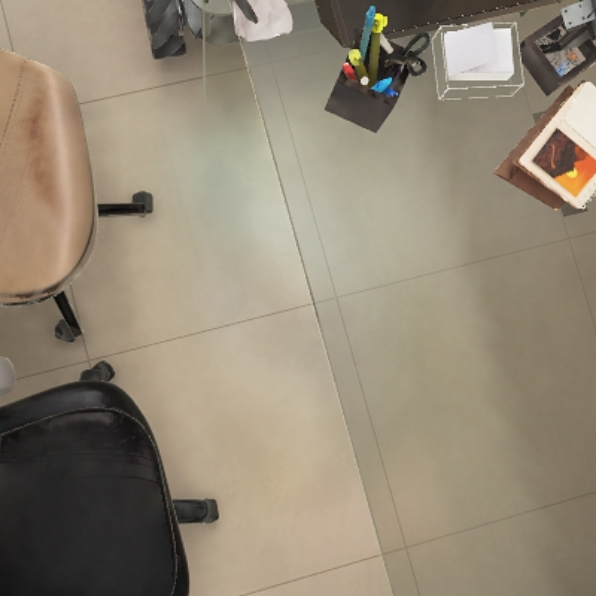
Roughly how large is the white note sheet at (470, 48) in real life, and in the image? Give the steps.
True size ≈ 6.9 cm
Edges: (445, 55), (494, 42)
Size in the image = √((494 − 445)² + (55 − 42)²) = 51 px
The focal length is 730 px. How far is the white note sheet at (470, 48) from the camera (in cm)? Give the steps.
Distance from the camera = focal length × true size ÷ size in the image = 730 × 6.9 ÷ 51 = 98.8 cm
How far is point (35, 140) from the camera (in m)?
1.199
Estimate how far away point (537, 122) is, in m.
1.019
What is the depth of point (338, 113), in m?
0.994
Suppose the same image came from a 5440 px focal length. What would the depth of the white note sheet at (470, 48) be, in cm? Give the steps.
Distance from the camera = focal length × true size ÷ size in the image = 5440 × 6.9 ÷ 51 = 736.0 cm
